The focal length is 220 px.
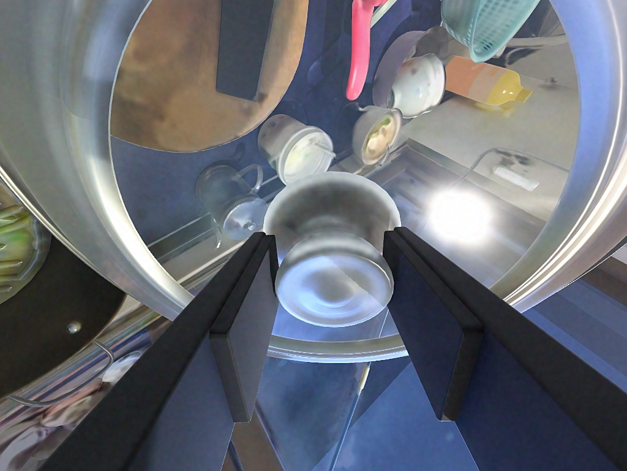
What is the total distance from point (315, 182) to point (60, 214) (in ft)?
0.34

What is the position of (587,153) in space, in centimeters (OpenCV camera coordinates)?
(7.8, -2.4, 6.3)

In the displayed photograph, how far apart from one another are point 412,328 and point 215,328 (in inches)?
1.63

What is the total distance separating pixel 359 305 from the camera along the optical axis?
0.07m

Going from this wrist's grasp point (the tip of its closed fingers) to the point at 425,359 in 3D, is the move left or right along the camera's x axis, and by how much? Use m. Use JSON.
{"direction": "right", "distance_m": 0.017}

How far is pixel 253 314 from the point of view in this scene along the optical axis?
0.05m

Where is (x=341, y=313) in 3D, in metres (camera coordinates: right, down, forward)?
(0.009, 0.024, 0.069)

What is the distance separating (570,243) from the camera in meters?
0.08

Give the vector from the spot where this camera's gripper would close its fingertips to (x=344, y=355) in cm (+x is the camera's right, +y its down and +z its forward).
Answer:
(1.4, 6.5, 6.3)

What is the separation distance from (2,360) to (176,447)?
15.51 inches

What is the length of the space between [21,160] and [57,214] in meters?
0.02

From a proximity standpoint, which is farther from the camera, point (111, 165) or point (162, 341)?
point (111, 165)

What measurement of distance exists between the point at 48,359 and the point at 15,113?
0.32 metres

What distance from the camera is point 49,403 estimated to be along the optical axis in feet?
0.85

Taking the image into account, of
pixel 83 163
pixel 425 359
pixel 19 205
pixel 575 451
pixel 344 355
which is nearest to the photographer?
pixel 575 451

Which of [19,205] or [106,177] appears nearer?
[106,177]

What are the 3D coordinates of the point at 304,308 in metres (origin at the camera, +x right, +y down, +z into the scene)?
(-0.003, 0.022, 0.068)

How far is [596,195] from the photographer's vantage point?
0.222 ft

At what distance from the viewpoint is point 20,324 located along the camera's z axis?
243 millimetres

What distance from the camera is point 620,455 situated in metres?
0.02

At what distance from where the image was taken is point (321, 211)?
2.76 inches

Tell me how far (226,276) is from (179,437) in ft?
0.08

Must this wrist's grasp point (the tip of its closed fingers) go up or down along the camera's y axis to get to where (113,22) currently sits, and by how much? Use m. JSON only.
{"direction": "up", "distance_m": 0.057}

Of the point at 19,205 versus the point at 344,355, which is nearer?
the point at 344,355

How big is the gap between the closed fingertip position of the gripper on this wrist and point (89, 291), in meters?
0.32

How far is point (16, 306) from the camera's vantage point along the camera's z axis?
241 mm

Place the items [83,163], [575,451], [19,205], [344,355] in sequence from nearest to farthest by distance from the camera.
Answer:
[575,451] → [83,163] → [344,355] → [19,205]
